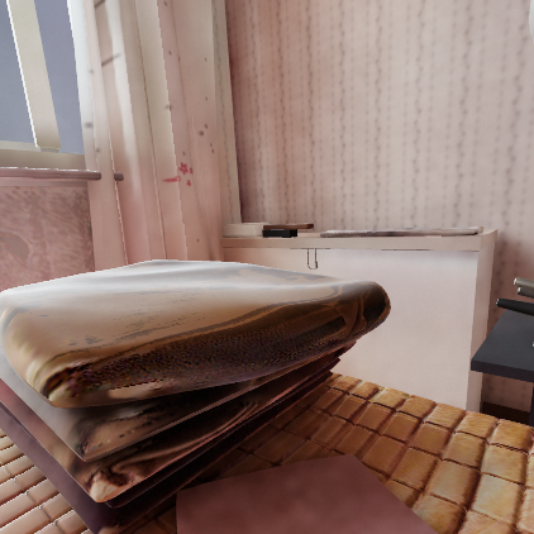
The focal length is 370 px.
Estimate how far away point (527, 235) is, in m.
0.97
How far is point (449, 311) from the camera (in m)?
0.92
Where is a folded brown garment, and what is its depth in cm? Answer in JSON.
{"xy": [105, 347], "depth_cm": 18.1}
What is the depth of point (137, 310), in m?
0.23
